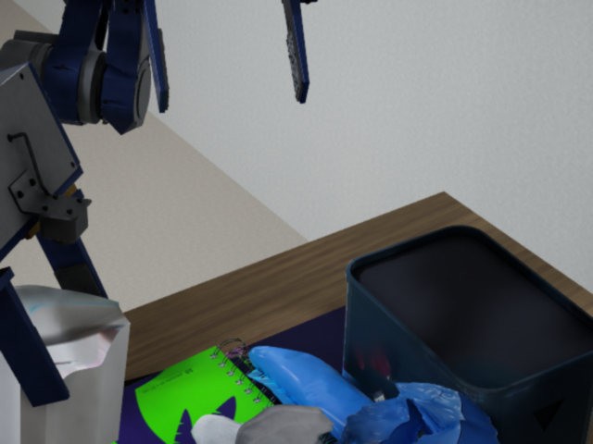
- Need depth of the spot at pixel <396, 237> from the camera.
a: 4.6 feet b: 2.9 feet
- a
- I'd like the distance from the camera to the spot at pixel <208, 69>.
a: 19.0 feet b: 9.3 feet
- b
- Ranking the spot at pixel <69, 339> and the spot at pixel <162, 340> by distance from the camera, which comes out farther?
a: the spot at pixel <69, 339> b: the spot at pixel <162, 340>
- b
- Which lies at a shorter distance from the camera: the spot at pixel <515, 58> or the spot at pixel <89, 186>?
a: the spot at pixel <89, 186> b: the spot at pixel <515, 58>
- b
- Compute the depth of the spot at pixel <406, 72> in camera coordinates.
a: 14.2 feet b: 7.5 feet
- b
